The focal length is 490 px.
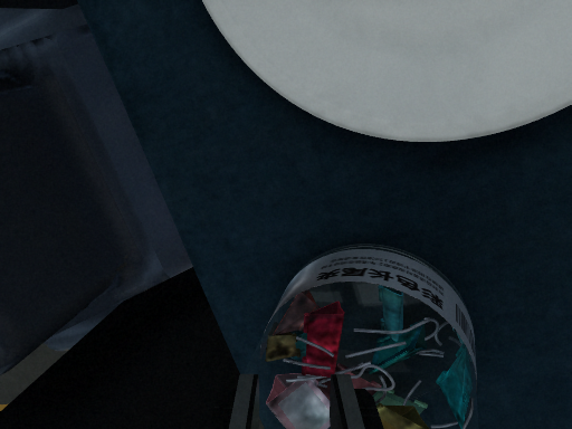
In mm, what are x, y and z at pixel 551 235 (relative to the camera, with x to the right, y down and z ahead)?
(118, 9, 219)

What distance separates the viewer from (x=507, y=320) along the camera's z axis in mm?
239

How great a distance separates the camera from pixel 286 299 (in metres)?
0.23

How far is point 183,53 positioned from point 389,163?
0.11m

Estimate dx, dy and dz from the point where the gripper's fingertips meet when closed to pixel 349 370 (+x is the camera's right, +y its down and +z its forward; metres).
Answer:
(0.025, 0.001, 0.044)

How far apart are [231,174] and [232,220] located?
25 millimetres

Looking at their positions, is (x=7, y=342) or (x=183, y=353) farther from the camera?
(x=183, y=353)

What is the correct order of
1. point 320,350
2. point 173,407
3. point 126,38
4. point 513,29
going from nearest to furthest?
point 513,29 < point 320,350 < point 126,38 < point 173,407

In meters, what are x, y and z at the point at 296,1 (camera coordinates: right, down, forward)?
(0.005, -0.090, 0.210)

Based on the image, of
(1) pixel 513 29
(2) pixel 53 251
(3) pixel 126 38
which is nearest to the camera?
(1) pixel 513 29

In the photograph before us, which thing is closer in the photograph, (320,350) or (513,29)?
(513,29)

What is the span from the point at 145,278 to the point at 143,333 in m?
0.09

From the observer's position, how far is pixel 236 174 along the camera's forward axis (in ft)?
0.83

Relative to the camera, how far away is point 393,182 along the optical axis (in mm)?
231

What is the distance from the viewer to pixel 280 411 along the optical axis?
234 millimetres

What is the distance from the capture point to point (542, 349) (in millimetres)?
240

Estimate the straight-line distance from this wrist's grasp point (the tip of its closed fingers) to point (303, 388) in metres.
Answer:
0.07

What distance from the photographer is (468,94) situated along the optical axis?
0.20m

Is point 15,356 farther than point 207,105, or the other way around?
point 15,356

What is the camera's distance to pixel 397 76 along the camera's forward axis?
206 millimetres

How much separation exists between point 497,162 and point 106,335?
0.48 m

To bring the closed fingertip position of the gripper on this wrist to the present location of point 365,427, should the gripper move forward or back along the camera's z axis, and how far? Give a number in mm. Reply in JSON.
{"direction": "back", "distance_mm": 21}

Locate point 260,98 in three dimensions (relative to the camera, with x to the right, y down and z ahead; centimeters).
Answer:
(-1.2, -5.5, 23.4)

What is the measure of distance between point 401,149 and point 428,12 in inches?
2.26

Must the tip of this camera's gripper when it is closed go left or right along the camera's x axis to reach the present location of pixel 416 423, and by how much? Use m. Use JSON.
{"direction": "right", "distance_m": 0.055}

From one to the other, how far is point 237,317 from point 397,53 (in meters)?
0.17

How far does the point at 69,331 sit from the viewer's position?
0.82 meters
